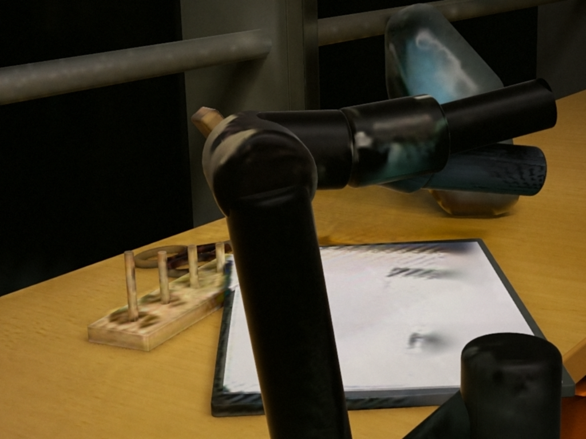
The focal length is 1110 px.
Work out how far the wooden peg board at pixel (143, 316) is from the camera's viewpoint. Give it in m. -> 0.836
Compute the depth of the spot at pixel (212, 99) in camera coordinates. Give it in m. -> 1.388
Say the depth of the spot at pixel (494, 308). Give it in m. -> 0.836
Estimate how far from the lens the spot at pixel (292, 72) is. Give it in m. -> 1.312
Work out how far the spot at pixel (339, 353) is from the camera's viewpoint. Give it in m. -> 0.760
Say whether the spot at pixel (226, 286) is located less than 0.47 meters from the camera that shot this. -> No
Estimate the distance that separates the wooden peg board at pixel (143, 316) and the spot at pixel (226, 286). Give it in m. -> 0.090
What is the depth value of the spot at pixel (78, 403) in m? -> 0.719
